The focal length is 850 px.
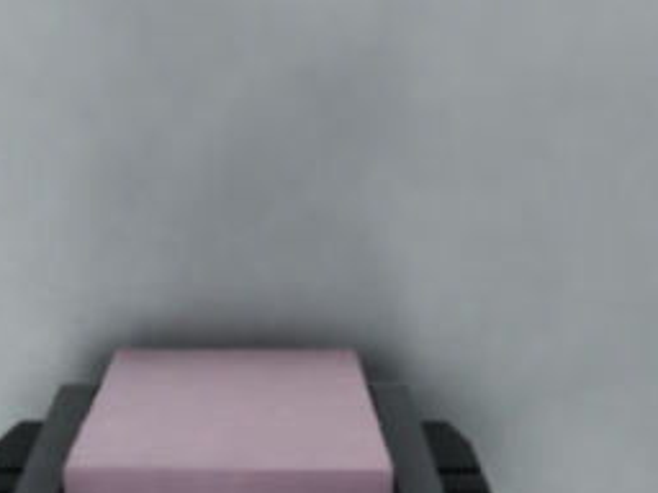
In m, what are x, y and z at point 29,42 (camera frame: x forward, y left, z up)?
(0.113, 0.041, 0.028)

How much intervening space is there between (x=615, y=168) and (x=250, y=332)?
0.187 ft

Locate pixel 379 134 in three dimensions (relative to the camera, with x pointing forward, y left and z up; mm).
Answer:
(120, -7, 16)

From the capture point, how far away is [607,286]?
128 millimetres

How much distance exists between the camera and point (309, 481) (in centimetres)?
9.3

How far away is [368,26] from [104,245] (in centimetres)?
4.8

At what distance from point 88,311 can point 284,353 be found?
0.095 ft

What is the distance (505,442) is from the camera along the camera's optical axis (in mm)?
133

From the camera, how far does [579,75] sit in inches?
4.75

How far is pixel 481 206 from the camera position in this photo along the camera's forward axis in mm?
124

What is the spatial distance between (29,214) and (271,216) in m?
0.035

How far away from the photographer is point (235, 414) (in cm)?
10.4

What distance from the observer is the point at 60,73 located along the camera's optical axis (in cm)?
11.4

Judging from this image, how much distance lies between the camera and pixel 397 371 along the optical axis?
12.9cm

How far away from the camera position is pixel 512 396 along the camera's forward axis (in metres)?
0.131

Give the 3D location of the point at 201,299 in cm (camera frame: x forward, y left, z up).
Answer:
(12.4, 1.9, -0.8)

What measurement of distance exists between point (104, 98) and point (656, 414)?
0.306 ft

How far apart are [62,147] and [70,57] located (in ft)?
0.042
